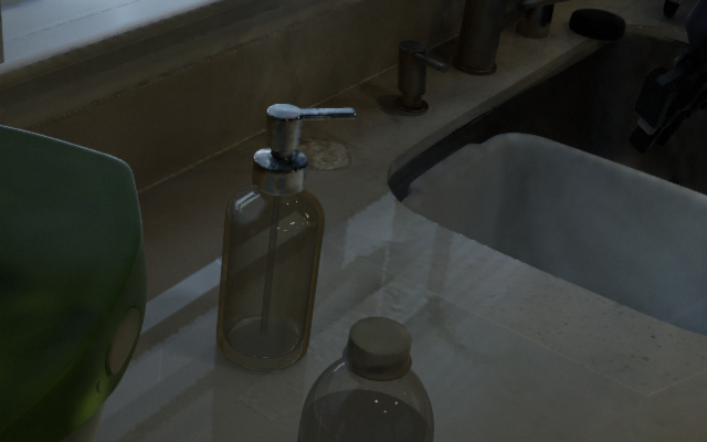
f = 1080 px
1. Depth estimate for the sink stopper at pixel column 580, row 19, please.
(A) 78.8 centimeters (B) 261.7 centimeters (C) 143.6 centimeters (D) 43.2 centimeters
(C)
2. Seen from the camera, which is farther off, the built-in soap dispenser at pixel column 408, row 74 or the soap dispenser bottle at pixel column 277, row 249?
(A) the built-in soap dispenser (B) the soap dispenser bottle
(A)
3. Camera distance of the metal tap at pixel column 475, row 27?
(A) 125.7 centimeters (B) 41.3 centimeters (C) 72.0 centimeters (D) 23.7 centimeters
(A)
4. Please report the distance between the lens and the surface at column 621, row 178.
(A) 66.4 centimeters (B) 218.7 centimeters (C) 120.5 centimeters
(C)
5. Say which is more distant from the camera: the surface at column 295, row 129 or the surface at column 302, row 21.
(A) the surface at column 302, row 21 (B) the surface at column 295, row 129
(A)
